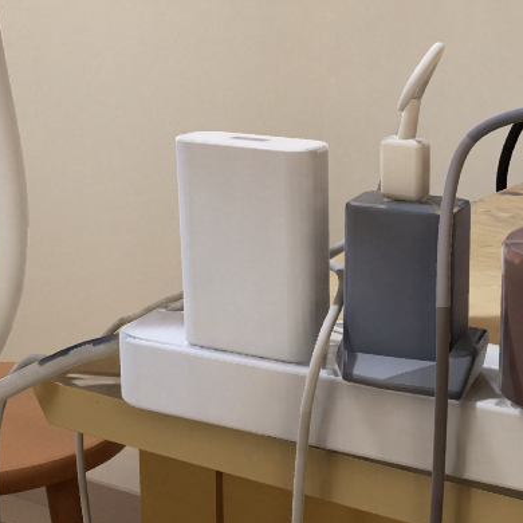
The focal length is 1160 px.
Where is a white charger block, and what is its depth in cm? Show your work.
Pixel: (240, 306)
Opposite edges: (251, 134), (255, 355)
Span in pixels = √((255 - 251)² + (355 - 134)²) = 221 px
Real span ≈ 7.3 cm
Depth = focal length · real span / span in pixels = 1160 · 7.3 / 221 = 38.3 cm
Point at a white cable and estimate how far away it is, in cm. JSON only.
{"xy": [338, 302], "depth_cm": 37.1}
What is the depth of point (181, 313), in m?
0.437
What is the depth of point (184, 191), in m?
0.382
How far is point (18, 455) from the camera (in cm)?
108.4
